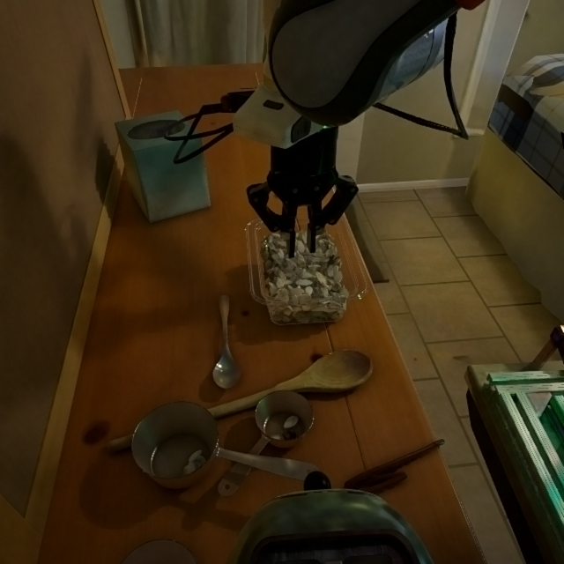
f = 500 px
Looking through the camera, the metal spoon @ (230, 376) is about 57.9 cm away.
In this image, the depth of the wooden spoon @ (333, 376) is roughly 58.2 cm.
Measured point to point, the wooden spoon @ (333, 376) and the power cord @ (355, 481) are 13.0 cm apart.
